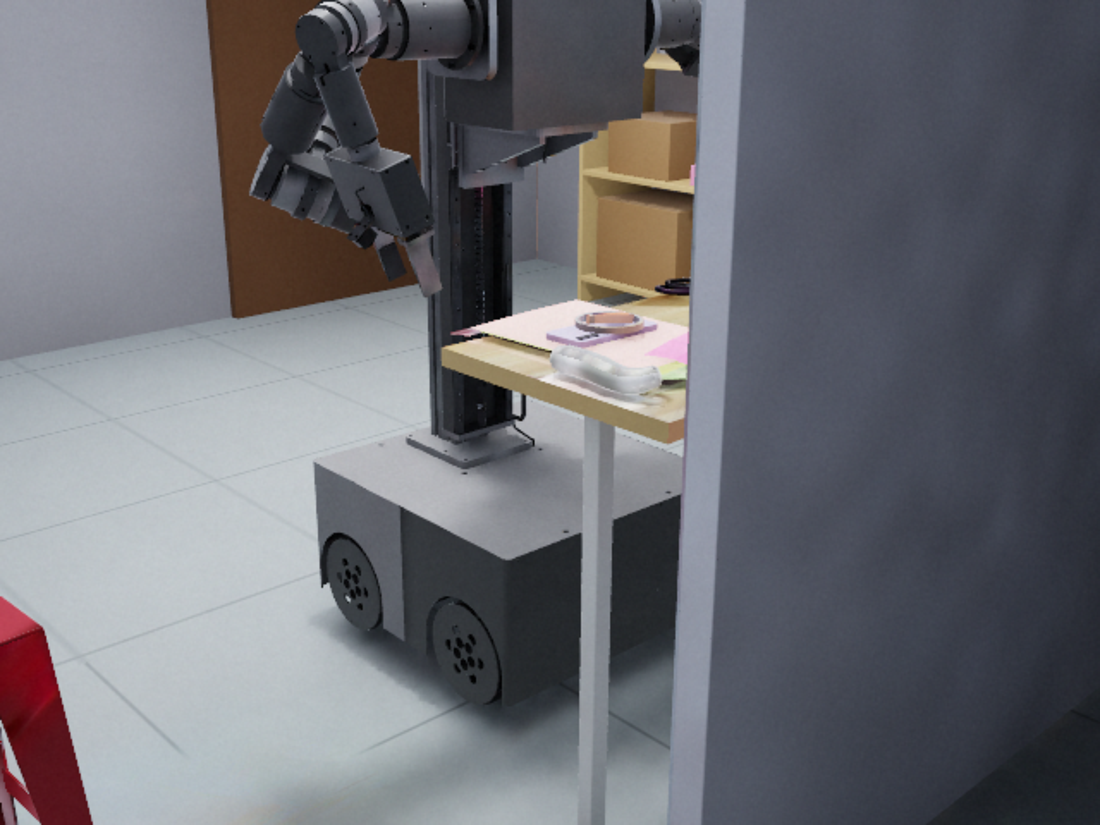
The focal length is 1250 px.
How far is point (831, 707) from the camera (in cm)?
157.7
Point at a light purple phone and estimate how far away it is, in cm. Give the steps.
Position in the image: (597, 339)
Endpoints: (546, 339), (654, 331)
Apparent span = sqrt((654 - 546)^2 + (339 - 331)^2) = 108 px
True span ≈ 14.9 cm
Distance from the camera = focal length * true span / apparent span = 1250 * 14.9 / 108 = 172.5 cm
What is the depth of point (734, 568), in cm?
135.4
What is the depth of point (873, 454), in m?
1.494
